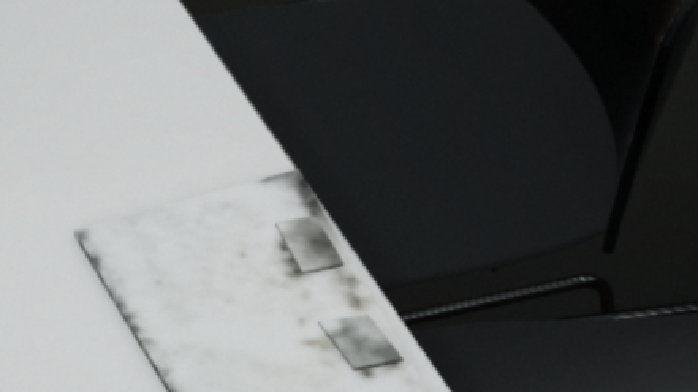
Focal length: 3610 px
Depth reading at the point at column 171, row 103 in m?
The depth of the point at column 171, row 103 is 3.11 m.

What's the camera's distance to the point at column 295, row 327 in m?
The camera sees the point at column 295, row 327 at a depth of 2.92 m.

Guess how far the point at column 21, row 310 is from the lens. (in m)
The point at column 21, row 310 has a depth from the camera of 2.92 m.

